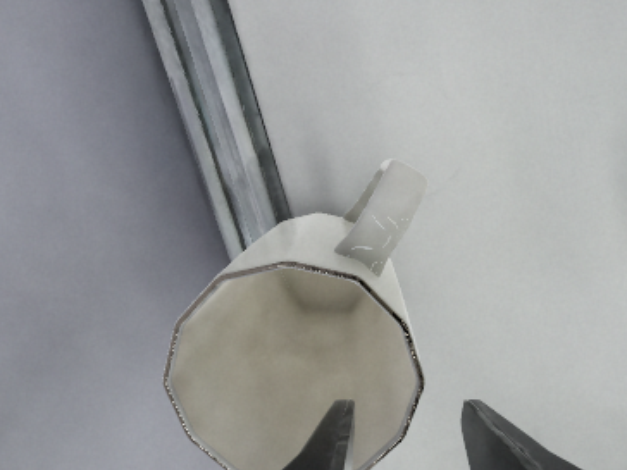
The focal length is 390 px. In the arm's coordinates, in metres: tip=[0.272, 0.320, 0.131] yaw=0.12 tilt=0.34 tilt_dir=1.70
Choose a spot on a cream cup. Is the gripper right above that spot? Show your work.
Cream cup: at (245, 400)
Going straight down, the gripper lands at: (388, 282)
Offset right in the image ~ -0.060 m
Offset up in the image ~ -0.031 m
Image right, in the arm's axes = (cos(yaw), sin(yaw)) = (cos(0.12), sin(0.12)) = (0.993, 0.120)
Image up, in the arm's axes = (-sin(yaw), cos(yaw)) = (-0.120, 0.993)
Move = offset right * image right + offset up * image up = -0.060 * (0.993, 0.120) + (-0.031) * (-0.120, 0.993) = (-0.056, -0.038) m
Goal = tip + move = (0.272, 0.320) + (-0.056, -0.038) = (0.216, 0.282) m
Distance to move = sqrt((-0.056)**2 + (-0.038)**2) = 0.068 m
Lined up (within 0.02 m)? 0.068 >= 0.02, so no
